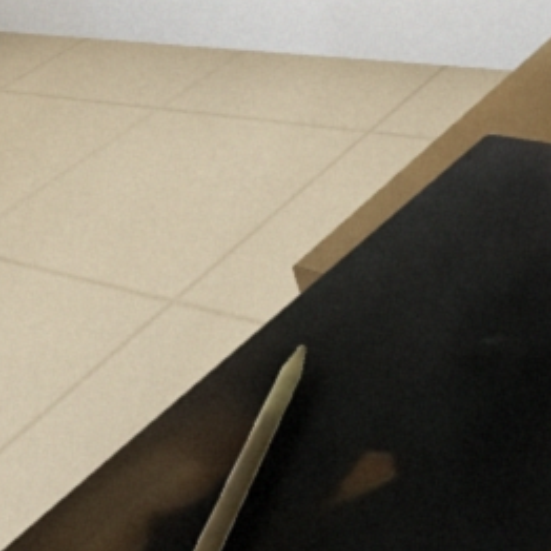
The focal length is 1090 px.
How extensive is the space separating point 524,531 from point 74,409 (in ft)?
4.75

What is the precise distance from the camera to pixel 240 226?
200.3 centimetres

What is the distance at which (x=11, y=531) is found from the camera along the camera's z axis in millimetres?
1475

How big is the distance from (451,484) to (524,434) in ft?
0.09

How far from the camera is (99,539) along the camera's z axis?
1.007ft

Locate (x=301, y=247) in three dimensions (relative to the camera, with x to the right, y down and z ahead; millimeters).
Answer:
(46, -49, 1886)

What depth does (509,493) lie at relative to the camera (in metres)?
0.28

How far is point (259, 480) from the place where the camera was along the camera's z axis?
30.9cm

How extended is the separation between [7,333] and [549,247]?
1.63m

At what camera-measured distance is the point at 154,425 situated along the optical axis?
0.34 m

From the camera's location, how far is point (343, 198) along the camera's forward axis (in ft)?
6.53

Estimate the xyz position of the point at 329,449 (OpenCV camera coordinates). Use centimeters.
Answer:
(1.5, 4.9, 31.2)

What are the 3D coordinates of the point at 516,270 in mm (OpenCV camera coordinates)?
(81, -2, 361)

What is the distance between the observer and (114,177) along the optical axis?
231.2 centimetres

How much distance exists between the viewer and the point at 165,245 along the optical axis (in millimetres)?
2016
